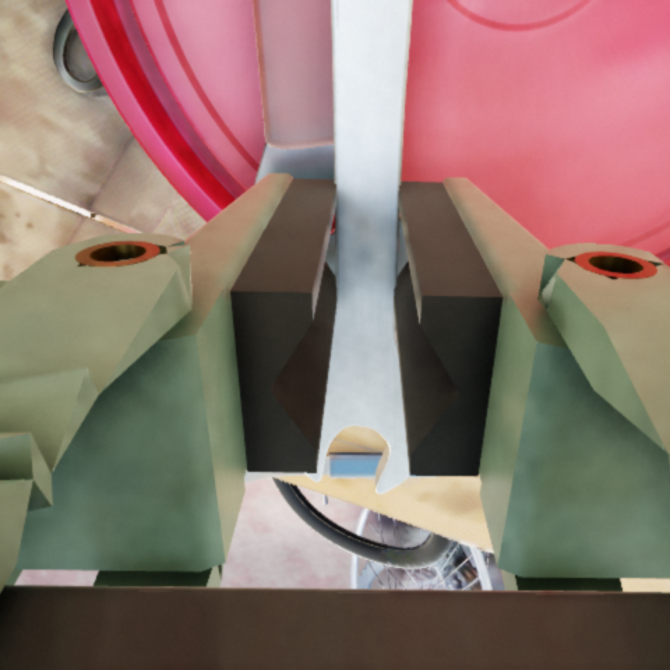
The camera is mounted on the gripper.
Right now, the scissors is 29 cm from the gripper tips.
